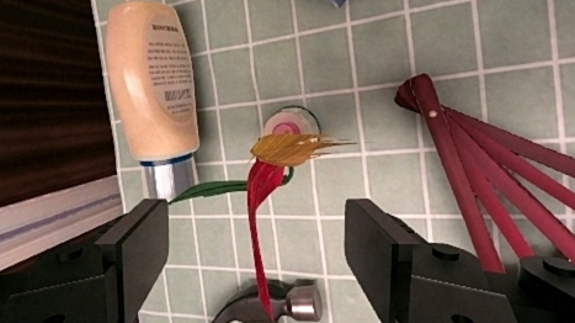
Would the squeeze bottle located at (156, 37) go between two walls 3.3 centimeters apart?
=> no
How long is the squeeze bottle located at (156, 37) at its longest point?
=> approximately 11.7 centimeters
